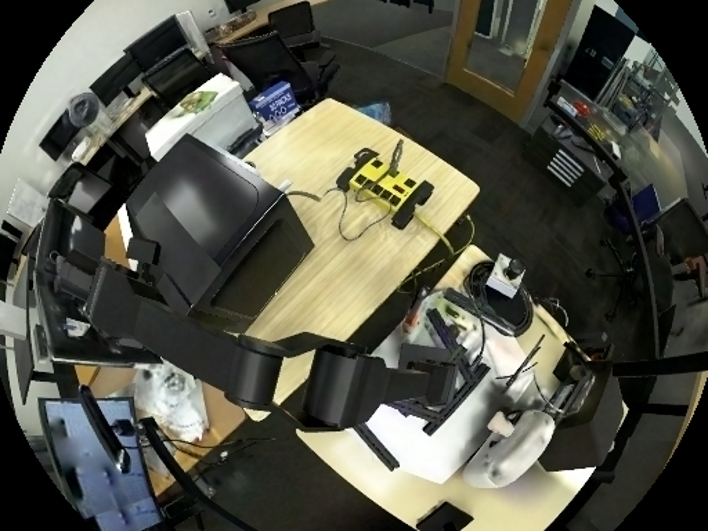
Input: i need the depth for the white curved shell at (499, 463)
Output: 34.1 centimetres
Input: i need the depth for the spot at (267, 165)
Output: 77.7 centimetres
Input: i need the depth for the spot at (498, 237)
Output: 147.8 centimetres
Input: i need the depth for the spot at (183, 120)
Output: 68.9 centimetres
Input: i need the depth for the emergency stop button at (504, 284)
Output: 50.5 centimetres
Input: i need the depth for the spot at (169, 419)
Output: 60.6 centimetres
